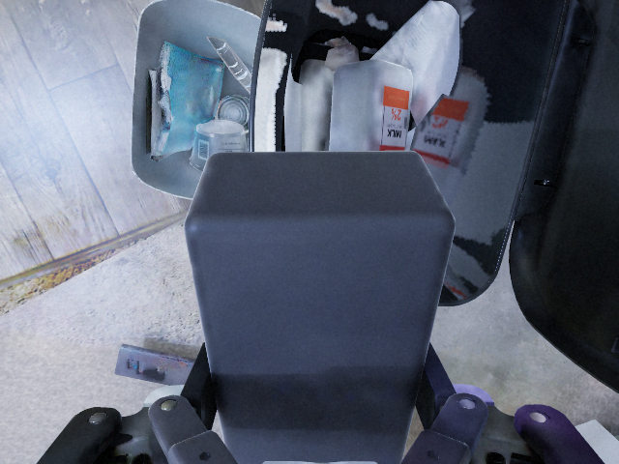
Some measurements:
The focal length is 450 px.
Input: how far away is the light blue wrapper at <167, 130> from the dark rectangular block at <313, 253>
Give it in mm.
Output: Around 673 mm.
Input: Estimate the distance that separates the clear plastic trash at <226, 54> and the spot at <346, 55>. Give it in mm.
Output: Just about 214 mm.
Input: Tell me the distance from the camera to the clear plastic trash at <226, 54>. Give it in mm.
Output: Maybe 804 mm.
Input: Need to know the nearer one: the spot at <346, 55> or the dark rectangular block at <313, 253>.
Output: Going with the dark rectangular block at <313, 253>.
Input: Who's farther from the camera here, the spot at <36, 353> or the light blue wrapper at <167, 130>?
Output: The spot at <36, 353> is more distant.
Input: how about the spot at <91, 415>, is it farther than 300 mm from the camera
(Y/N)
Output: N
